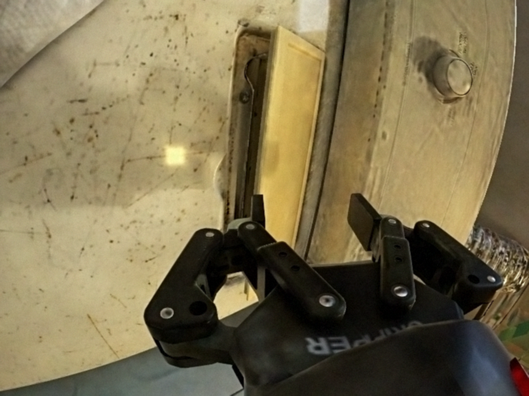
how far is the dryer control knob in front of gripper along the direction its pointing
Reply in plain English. About 29 mm along the axis.
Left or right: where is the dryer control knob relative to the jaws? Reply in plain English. The dryer control knob? right.
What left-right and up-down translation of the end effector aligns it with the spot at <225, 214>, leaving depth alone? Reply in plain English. About 59 mm left and 28 mm down.
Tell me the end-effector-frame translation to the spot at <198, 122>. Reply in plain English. That's 70 mm left, 53 mm up and 15 mm forward.
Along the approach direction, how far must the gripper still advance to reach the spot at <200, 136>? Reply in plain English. 16 mm or so.
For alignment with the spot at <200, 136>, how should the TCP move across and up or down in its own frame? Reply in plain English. Aligning the claw with the spot at <200, 136> in gripper coordinates takes 70 mm left and 43 mm up.
